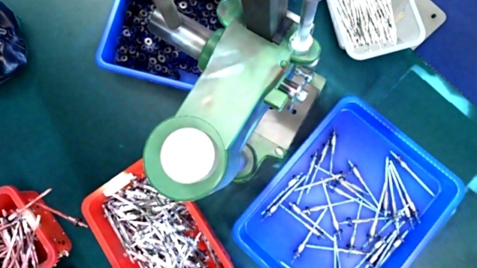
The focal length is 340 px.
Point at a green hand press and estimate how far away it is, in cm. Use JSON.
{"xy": [240, 75], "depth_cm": 24.2}
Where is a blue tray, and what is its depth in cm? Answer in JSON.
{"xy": [286, 233], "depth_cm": 55.2}
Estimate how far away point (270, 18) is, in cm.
20.8
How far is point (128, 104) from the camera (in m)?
0.61
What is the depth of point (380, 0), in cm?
57.9
